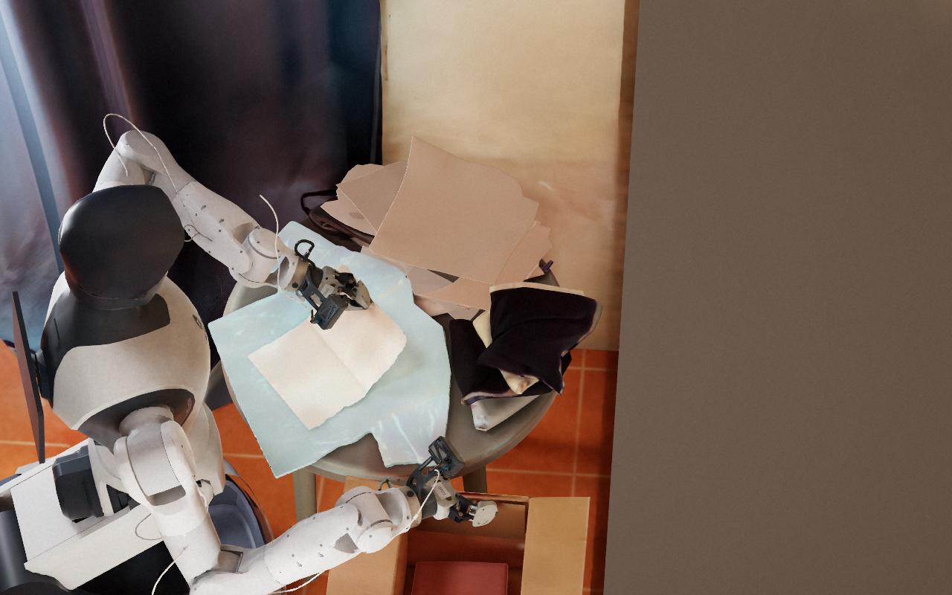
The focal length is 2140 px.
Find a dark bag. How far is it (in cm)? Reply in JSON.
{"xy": [321, 220], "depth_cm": 449.9}
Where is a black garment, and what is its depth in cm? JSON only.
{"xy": [540, 345], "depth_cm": 413.3}
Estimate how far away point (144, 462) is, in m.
3.687
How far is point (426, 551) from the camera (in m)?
4.286
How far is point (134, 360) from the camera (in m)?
3.724
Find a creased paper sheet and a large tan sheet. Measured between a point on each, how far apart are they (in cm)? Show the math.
Creased paper sheet: pixel (323, 381), depth ≈ 427.6 cm
Large tan sheet: pixel (447, 205), depth ≈ 451.7 cm
Difference in the image plane ≈ 43.6 cm
Depth difference = 451.7 − 427.6 = 24.1 cm
Straight-line distance = √(difference in the image plane² + depth difference²) = √(43.6² + 24.1²) = 49.8 cm
